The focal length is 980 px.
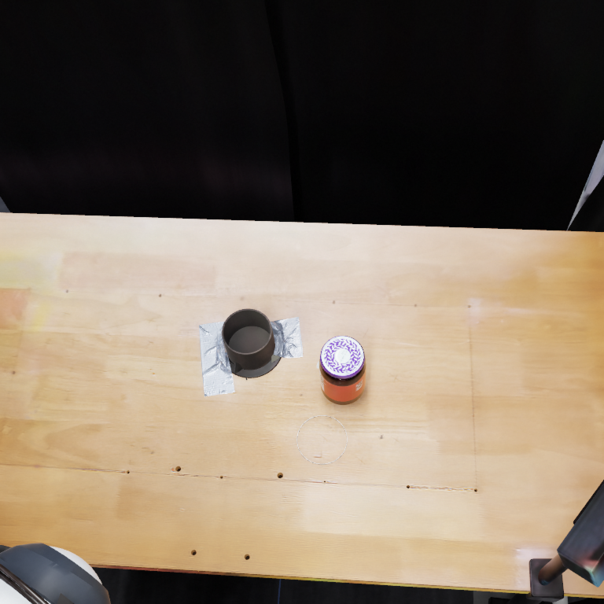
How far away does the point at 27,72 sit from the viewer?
5.877 feet

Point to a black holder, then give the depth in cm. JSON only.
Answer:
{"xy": [251, 341], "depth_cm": 160.1}

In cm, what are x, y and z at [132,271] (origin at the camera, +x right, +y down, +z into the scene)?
(-28.8, -5.2, 166.9)

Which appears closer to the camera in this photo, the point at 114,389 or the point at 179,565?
the point at 179,565

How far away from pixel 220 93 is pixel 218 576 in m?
1.154

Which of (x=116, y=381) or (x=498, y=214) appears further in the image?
(x=498, y=214)

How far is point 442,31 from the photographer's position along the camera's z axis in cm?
160.8

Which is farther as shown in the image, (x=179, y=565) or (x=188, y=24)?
(x=188, y=24)

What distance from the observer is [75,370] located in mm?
1600

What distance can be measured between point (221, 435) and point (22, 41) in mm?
768

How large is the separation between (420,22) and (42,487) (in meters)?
0.955

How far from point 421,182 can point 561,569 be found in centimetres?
95.6

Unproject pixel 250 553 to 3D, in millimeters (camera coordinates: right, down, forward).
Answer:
(-77, 375, 1465)

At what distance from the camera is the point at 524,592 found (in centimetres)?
143.8

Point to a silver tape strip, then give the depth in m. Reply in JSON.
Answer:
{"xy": [221, 374], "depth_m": 1.584}

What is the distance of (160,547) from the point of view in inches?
58.07

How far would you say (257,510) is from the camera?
149.1 cm

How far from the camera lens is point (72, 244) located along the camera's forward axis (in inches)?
66.78

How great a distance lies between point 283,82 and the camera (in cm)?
187.1
